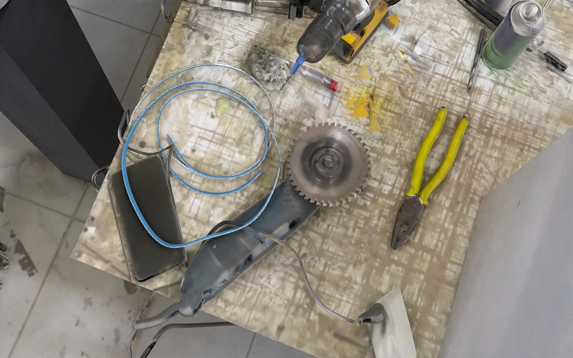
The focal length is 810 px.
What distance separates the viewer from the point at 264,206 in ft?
3.450

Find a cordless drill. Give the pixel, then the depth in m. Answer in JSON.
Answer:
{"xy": [348, 20], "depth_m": 0.983}

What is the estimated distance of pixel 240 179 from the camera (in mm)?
1137

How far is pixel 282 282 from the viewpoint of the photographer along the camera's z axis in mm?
1105

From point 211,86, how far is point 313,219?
242 mm

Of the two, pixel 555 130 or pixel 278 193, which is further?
pixel 555 130

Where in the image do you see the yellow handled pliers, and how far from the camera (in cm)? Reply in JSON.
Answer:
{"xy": [412, 202], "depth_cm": 112.5}

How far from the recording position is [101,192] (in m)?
1.126

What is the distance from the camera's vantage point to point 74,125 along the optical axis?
146.0cm

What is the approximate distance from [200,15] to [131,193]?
28.7cm

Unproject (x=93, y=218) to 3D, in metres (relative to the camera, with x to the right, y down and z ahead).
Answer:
(-0.265, 0.054, 1.118)

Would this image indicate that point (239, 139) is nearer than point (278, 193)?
No

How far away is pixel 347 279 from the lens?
3.638 feet

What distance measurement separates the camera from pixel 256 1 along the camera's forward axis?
117.7cm

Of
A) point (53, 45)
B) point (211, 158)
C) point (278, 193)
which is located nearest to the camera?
point (278, 193)

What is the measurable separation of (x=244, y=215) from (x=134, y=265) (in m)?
0.165

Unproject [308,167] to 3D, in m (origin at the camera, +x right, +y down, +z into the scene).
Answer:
(0.029, -0.015, 1.048)

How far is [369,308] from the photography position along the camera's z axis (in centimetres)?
110.1

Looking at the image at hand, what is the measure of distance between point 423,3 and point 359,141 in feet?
0.924

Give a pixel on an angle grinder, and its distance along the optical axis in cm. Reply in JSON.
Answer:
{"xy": [327, 163], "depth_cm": 104.1}
